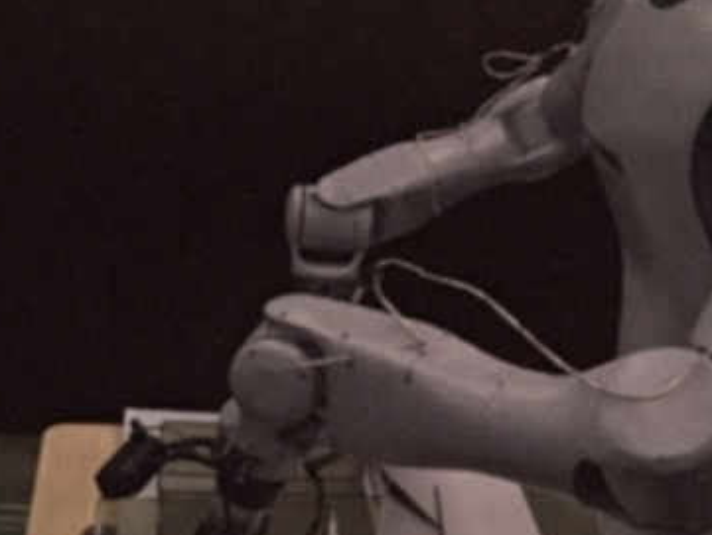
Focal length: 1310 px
Ranking the spot at (464, 466) and the spot at (192, 267) by depth, the farther comes out as the spot at (192, 267).
The spot at (576, 283) appears at a camera distance of 2.8 m.
The range from the camera to the spot at (468, 70) is 2.6 m.
From the lens, the spot at (14, 70) is about 2.5 m away.
Along the camera's viewing axis, the spot at (107, 358) is 2.7 m out.
The Euclidean distance from the spot at (192, 267) to the spot at (464, 466) measures 1.8 m.
From the spot at (253, 222) to the spot at (14, 70) it is 0.5 m.
